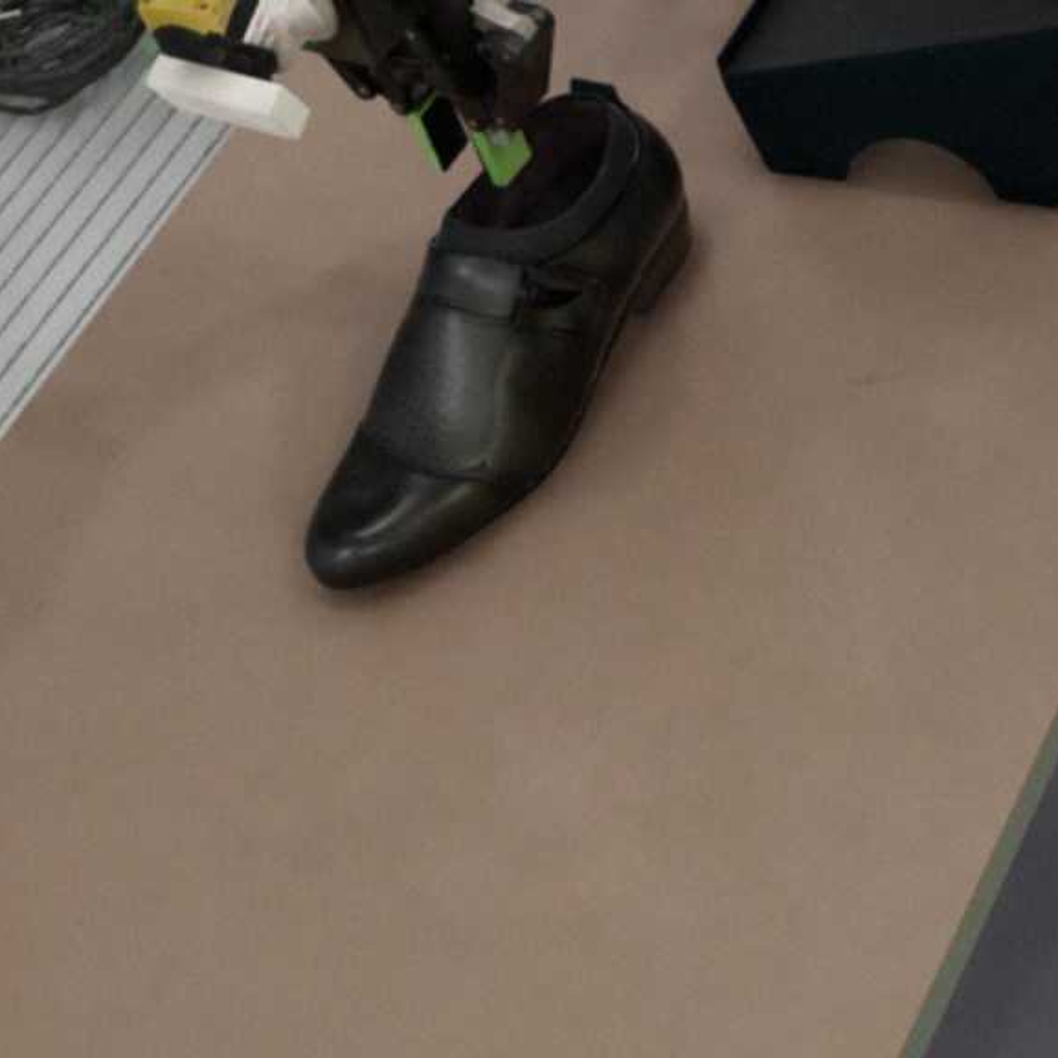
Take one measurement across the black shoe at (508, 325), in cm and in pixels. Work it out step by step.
True size ≈ 26.3 cm
Edge pixels: (346, 589), (640, 113)
Size in pixels = √((640 − 346)² + (589 − 113)²) = 559 px
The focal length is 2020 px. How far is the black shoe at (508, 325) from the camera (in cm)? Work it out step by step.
Depth = focal length × true size / size in pixels = 2020 × 26.3 / 559 = 95.0 cm
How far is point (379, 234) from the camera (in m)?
1.108
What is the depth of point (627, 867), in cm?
80.3
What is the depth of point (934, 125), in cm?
93.0
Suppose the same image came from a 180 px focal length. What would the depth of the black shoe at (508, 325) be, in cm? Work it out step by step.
Depth = focal length × true size / size in pixels = 180 × 26.3 / 559 = 8.5 cm
